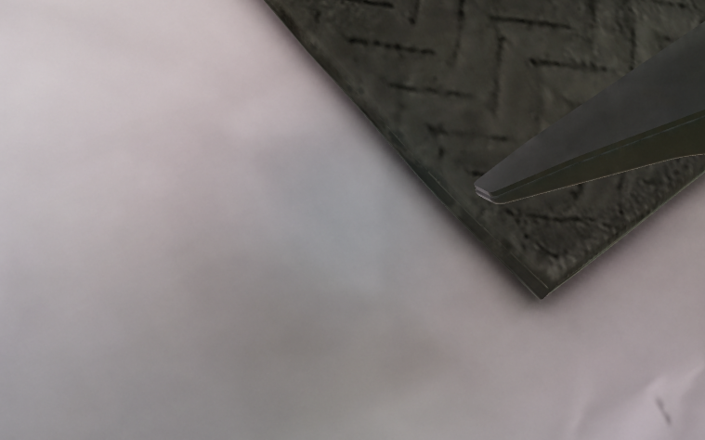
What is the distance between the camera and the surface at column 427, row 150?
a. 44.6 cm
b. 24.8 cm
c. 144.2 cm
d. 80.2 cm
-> a. 44.6 cm
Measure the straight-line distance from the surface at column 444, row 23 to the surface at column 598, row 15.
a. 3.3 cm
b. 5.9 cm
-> b. 5.9 cm
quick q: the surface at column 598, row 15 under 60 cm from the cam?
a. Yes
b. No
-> a. Yes
